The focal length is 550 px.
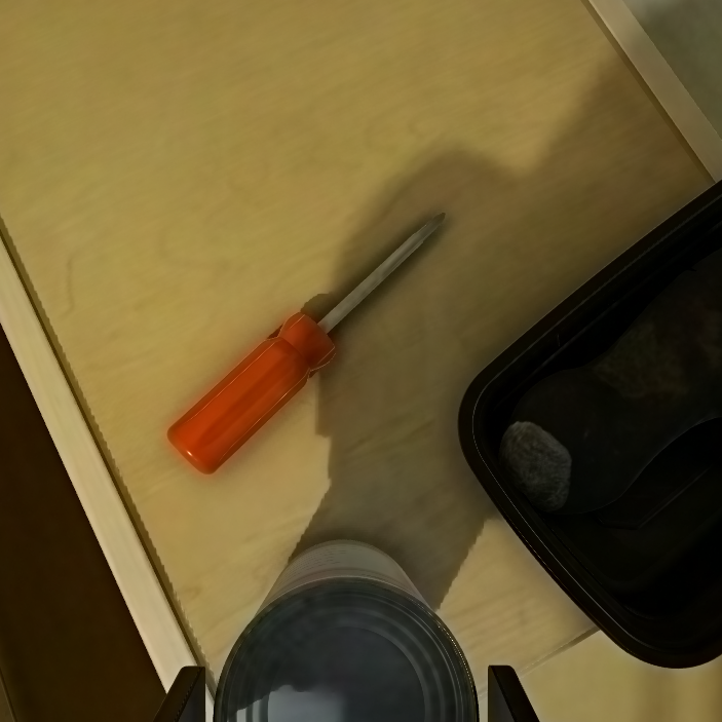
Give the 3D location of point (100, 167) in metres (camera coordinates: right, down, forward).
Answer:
(-0.144, -0.106, 0.306)

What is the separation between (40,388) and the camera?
0.897 ft

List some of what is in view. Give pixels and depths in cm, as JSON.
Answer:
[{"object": "black sock", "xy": [708, 347], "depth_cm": 23.1}, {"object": "screwdriver", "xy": [281, 380], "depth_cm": 25.5}, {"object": "can", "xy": [312, 720], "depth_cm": 15.5}]

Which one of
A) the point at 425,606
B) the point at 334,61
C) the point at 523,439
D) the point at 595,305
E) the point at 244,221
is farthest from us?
the point at 334,61

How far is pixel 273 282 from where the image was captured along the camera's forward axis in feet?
0.972

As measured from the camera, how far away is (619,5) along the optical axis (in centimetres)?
33.5

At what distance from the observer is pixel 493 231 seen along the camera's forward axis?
30.8cm

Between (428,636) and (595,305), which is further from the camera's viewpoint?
(595,305)

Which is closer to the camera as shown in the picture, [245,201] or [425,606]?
[425,606]

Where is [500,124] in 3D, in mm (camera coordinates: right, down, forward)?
(79, -134, 322)

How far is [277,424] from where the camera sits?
28.0cm

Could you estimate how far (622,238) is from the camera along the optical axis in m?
0.310

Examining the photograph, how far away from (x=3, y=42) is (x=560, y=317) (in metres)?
0.344

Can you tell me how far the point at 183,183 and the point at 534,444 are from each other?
0.750ft

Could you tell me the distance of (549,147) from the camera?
32.0 cm

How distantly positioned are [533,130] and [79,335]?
0.274 metres

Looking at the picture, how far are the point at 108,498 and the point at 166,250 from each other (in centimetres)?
13.2

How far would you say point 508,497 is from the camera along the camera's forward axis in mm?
237
